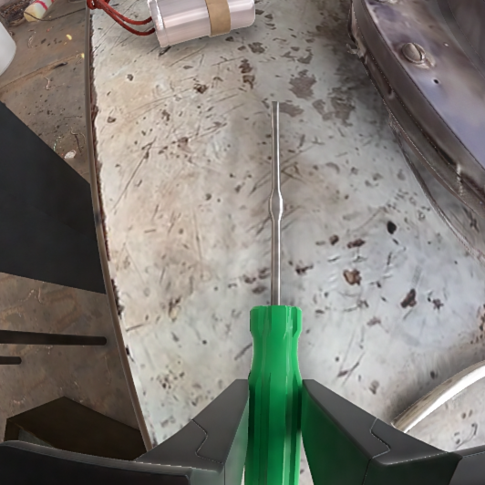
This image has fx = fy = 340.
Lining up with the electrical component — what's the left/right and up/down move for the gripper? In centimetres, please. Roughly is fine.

left: 2 cm, up: 15 cm

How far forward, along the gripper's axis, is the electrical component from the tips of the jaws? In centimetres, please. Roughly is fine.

5 cm

